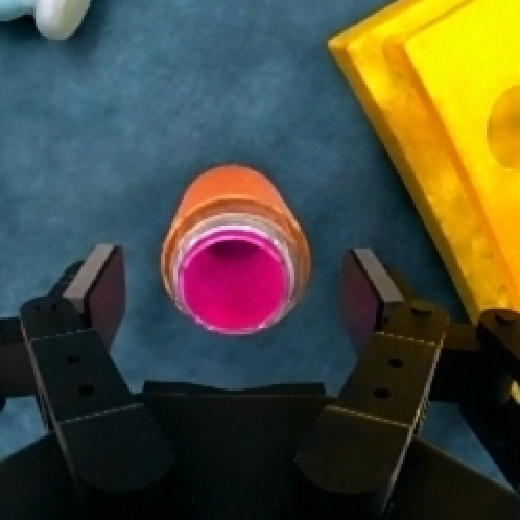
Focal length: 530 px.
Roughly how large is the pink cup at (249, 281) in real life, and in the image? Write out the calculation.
Real size ≈ 3.2 cm
Opposite edges: (180, 281), (288, 281)
Apparent size = 288 − 180 = 108 px
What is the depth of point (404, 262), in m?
0.216
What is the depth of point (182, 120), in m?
0.203
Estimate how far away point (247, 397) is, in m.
0.081
